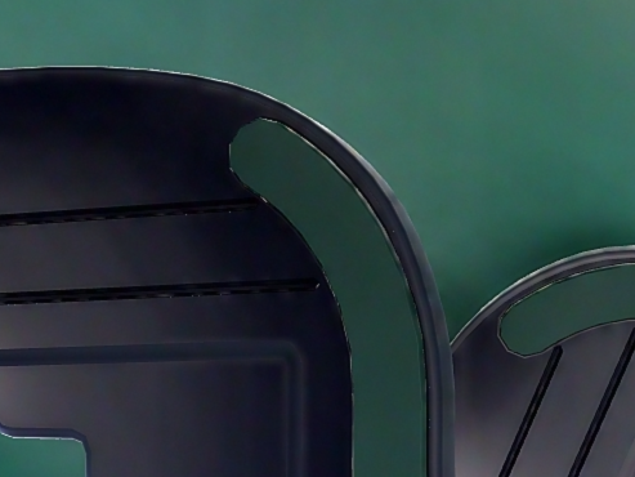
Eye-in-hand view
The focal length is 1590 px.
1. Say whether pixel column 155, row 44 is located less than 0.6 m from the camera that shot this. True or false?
True
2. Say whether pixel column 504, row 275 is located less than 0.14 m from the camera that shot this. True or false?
False
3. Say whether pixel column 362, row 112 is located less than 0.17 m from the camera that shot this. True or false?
False
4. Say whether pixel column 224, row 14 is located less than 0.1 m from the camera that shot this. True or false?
False
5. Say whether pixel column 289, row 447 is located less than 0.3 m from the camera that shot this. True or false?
True
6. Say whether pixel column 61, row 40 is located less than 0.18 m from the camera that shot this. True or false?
False
